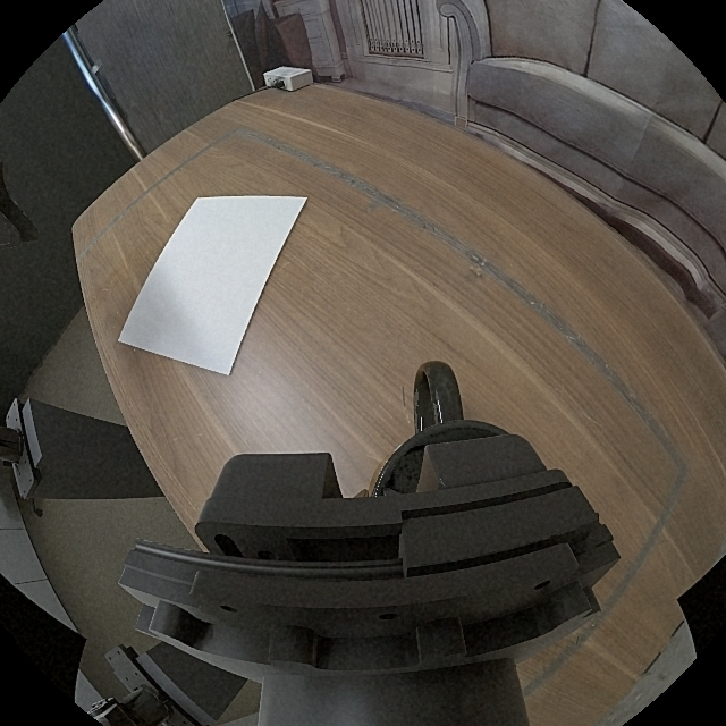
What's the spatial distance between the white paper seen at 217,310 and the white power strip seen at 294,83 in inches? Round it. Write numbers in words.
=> twenty-seven inches
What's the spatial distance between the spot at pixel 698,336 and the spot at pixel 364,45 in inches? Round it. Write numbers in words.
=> thirty-three inches
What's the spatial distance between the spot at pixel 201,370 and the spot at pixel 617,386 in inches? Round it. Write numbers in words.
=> twenty inches
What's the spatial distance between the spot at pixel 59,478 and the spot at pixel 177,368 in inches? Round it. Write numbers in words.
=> seventeen inches
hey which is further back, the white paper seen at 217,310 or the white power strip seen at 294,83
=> the white power strip
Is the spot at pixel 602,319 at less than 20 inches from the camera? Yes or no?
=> yes
